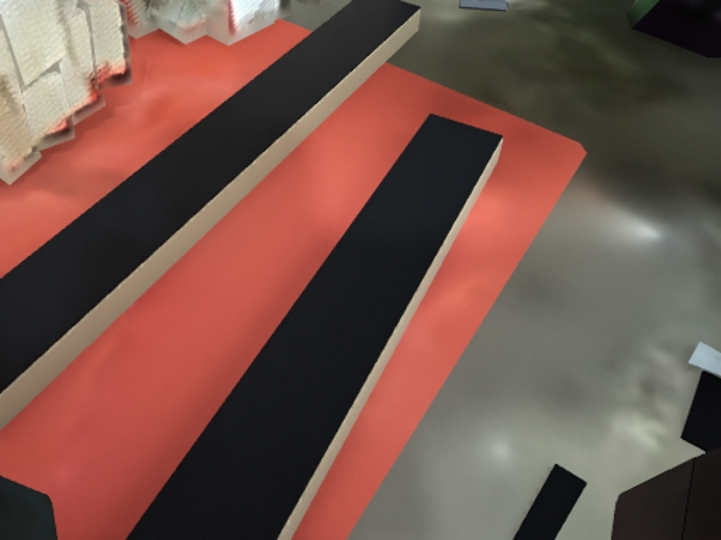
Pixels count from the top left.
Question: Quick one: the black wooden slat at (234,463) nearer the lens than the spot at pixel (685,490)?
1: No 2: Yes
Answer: 1

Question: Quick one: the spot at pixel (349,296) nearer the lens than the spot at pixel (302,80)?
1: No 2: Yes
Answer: 2

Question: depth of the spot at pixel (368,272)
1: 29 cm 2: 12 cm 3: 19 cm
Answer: 1

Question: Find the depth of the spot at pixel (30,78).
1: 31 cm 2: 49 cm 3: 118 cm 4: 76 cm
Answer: 1

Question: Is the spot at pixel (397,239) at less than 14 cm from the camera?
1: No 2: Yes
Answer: 1

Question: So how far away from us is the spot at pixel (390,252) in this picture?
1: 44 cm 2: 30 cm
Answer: 2

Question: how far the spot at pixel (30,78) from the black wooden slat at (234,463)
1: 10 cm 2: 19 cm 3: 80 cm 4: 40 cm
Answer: 2

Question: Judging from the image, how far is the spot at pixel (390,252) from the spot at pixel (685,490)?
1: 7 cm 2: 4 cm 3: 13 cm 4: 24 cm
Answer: 4

